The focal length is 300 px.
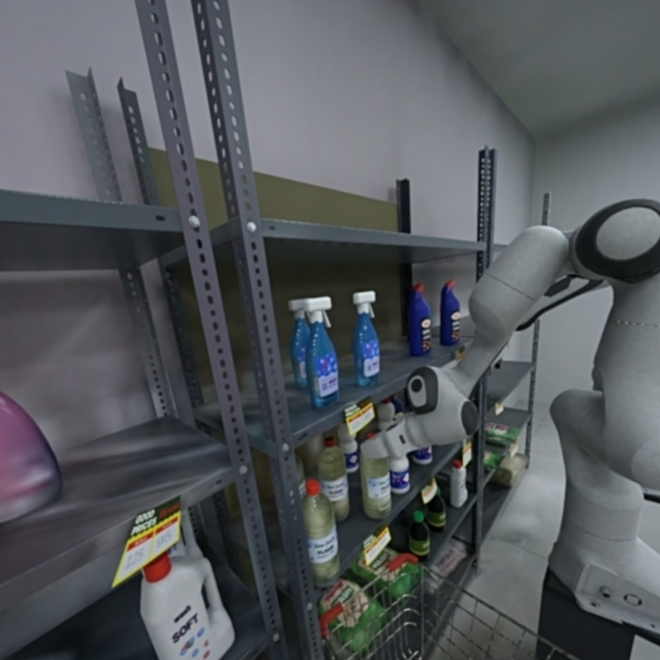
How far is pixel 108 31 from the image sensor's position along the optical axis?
0.75 metres

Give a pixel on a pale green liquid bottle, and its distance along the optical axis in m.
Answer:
(377, 475), 0.772 m

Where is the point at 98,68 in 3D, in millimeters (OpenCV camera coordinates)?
(-493, -532, 734)

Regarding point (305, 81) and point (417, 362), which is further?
point (305, 81)

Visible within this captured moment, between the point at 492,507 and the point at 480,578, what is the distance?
0.46m

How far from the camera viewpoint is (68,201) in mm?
344

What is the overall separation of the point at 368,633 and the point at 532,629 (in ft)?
3.13

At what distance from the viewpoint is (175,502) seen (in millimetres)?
392

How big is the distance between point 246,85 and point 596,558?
56.09 inches

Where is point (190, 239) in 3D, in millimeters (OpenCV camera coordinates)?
(-190, -111, 433)

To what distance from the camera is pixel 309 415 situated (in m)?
0.65

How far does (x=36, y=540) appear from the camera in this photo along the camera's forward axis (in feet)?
1.08

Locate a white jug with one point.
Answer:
(178,638)

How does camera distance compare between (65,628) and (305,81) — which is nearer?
(65,628)

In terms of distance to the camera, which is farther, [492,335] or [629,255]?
[492,335]

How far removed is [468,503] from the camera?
1325 millimetres

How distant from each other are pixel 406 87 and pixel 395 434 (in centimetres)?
166.4

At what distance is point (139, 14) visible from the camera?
40.6 centimetres

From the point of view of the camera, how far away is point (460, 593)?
1.32 m
